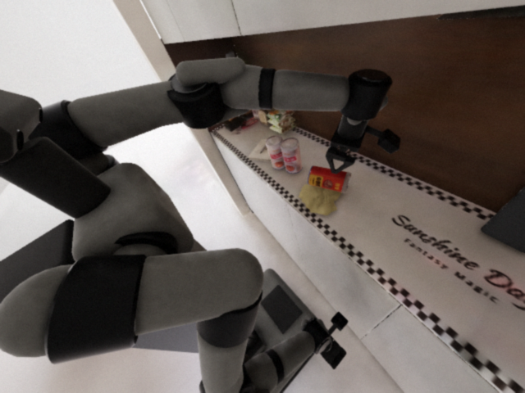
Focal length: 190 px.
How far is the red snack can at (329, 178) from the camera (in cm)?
55.9
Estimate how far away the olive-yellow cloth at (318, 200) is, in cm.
61.1
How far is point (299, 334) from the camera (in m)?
0.502
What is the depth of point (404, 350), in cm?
52.5
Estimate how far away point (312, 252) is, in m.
0.746
